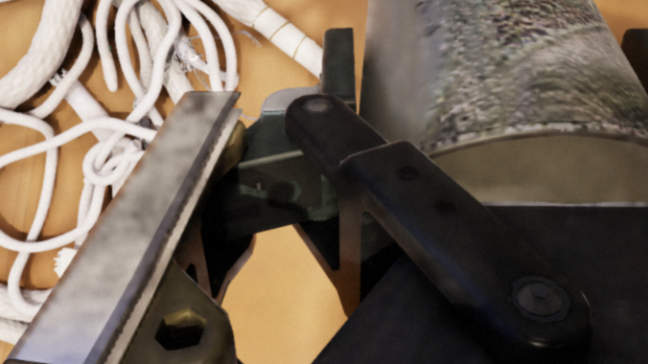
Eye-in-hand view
Tell me how far the end effector's fingertips are from the thick white rope near (65, 11). -> Estimated at 27.3 cm.
Tell me how far the end effector's fingertips are from the tangled white cord near (96, 184). -> Estimated at 27.7 cm.
